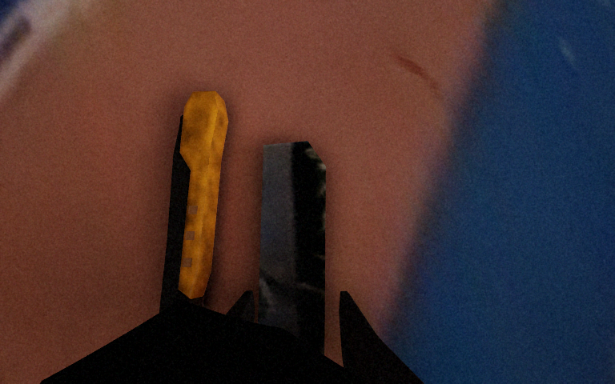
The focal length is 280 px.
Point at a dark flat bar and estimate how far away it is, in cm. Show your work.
Position in the image: (287, 174)
Edge pixels: (260, 247), (324, 248)
Apparent span = √((324 − 260)² + (248 − 247)²) = 64 px
Physical span ≈ 3.1 cm
Depth = focal length × physical span ÷ apparent span = 280 × 3.1 ÷ 64 = 13.6 cm
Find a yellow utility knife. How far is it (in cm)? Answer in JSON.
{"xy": [182, 257], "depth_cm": 13.0}
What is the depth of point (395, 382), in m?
0.07
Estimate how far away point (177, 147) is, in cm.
14.5
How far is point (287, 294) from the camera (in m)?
0.13
